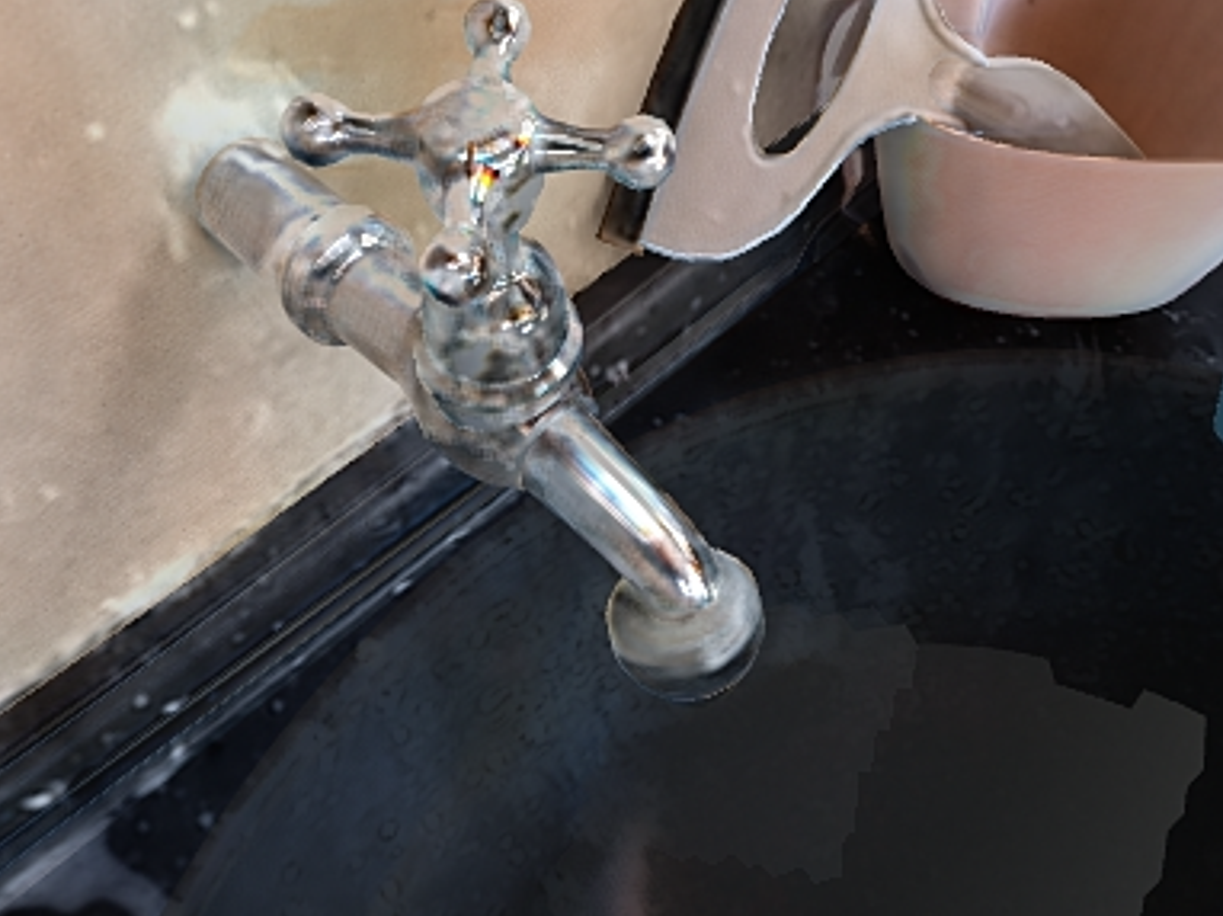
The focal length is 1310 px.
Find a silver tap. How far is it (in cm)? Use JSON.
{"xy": [709, 632], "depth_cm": 20.2}
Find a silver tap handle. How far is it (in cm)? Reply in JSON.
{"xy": [456, 158], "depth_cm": 15.9}
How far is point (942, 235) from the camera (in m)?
0.365
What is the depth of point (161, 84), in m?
0.224
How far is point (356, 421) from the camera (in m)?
0.319
